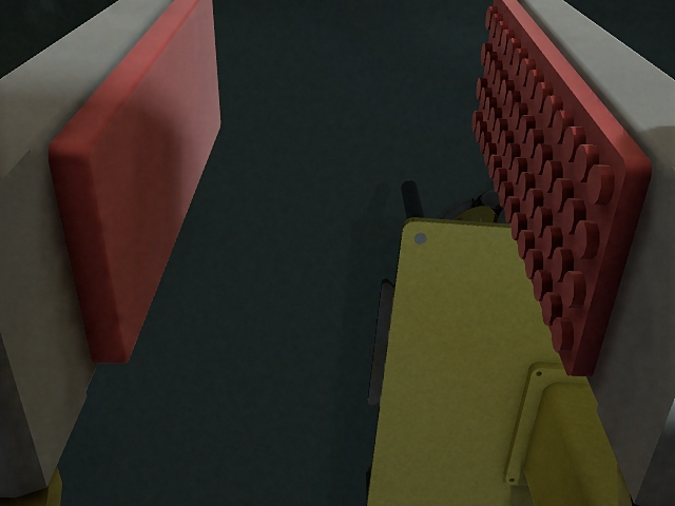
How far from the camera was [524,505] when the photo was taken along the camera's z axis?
2.938ft

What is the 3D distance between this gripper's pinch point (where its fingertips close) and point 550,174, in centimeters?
4.6

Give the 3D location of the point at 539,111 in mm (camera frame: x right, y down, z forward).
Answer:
(21, -14, 72)

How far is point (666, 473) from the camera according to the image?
5.1 centimetres

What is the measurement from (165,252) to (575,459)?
696mm

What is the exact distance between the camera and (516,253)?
2.391 feet

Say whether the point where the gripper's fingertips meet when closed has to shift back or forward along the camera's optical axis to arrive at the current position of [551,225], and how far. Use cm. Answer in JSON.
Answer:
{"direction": "back", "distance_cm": 3.4}

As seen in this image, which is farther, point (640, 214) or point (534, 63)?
point (534, 63)

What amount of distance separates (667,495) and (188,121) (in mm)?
64

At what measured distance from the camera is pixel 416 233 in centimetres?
71.9

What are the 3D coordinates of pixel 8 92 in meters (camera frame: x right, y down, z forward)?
(-0.027, -0.013, 0.059)

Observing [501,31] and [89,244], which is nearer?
[89,244]

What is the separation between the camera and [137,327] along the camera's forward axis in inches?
2.62

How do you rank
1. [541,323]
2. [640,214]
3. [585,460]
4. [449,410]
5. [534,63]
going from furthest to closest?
[449,410] > [541,323] > [585,460] > [534,63] > [640,214]

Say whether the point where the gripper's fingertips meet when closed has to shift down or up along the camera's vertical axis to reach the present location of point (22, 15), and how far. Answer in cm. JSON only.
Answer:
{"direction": "up", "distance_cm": 9.6}

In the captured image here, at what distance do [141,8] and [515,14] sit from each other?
0.04 meters

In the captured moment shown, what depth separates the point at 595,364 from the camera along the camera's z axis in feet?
0.20

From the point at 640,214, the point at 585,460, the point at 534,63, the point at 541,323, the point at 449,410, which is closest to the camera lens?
the point at 640,214

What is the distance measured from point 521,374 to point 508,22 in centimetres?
75.3

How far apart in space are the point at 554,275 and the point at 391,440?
81.4cm

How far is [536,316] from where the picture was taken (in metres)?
0.76

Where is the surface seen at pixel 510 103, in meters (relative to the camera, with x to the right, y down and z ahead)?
(0.021, -0.018, 0.084)

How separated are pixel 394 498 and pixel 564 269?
34.83 inches

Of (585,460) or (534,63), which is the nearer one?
(534,63)

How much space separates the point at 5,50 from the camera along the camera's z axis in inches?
14.77

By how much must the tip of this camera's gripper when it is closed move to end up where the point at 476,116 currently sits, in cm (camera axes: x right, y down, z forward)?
(1.9, 0.7, 0.1)

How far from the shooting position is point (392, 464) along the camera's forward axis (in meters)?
0.86
